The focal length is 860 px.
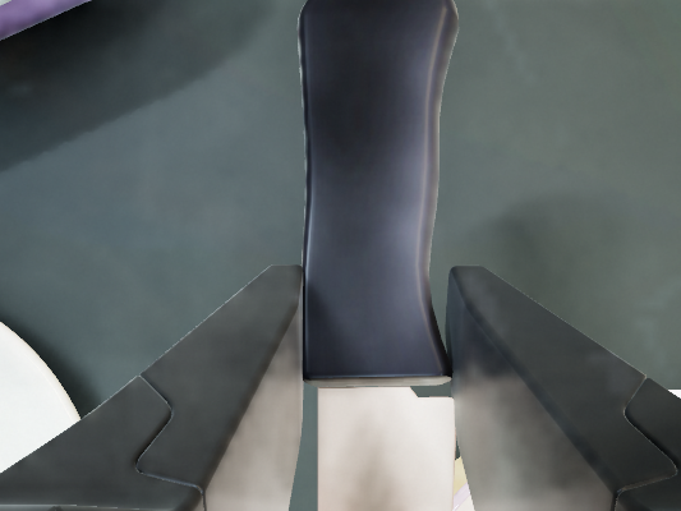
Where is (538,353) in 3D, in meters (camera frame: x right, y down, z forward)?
(0.018, 0.009, 0.079)

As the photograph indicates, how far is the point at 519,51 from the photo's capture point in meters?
0.18

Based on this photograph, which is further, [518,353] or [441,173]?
[441,173]

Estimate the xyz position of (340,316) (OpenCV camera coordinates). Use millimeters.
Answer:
(0, 7, 102)

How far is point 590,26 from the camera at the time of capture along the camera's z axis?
0.611 ft

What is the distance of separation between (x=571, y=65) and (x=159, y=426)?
0.15m

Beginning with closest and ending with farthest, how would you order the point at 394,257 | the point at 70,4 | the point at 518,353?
1. the point at 518,353
2. the point at 394,257
3. the point at 70,4

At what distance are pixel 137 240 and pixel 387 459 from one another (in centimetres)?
9.5

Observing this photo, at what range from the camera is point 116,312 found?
17.7 centimetres

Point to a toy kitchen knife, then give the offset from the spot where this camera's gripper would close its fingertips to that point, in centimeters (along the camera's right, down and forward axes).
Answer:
(358, 156), offset (-0.1, -1.8, -0.3)

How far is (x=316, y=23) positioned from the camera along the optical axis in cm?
11.1

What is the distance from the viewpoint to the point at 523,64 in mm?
185

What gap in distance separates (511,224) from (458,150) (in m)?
0.02

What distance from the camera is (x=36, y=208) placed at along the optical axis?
0.18m

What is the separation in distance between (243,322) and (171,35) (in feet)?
0.37

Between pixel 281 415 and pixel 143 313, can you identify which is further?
pixel 143 313

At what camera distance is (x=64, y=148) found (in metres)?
0.18

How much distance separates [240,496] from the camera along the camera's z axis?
0.228ft
